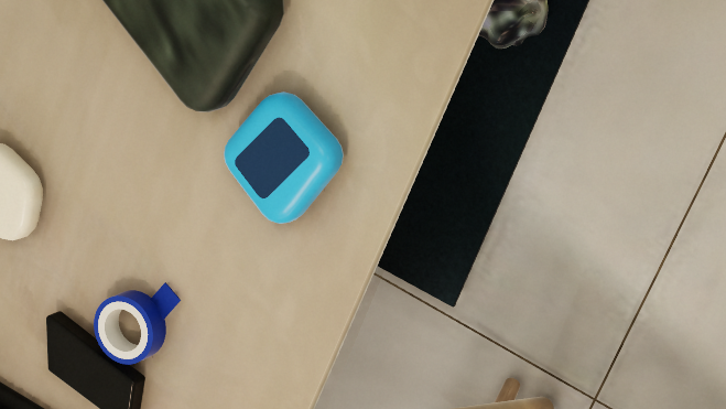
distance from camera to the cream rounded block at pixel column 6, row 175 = 1.10 m
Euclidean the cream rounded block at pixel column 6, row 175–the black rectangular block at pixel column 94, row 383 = 0.16 m
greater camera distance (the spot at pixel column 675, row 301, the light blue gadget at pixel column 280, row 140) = The spot at pixel column 675, row 301
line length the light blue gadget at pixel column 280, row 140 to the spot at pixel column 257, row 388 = 0.19 m
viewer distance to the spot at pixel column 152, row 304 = 1.08 m
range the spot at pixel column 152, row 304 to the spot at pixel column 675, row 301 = 0.79 m
